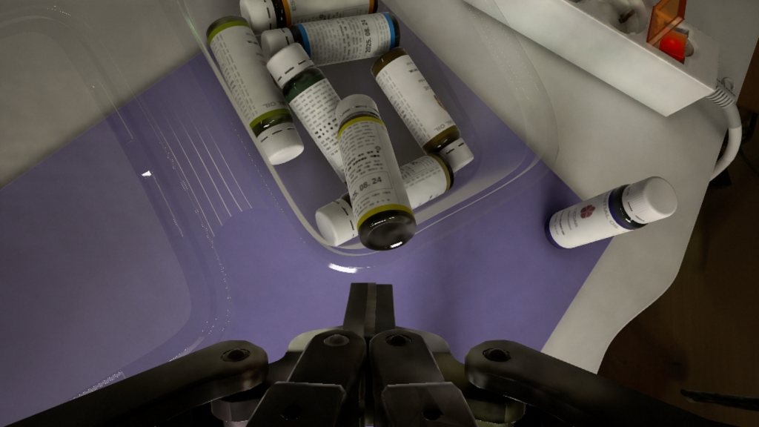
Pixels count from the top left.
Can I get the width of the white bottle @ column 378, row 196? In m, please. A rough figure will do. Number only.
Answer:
0.02
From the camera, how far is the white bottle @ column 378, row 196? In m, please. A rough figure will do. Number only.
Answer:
0.19
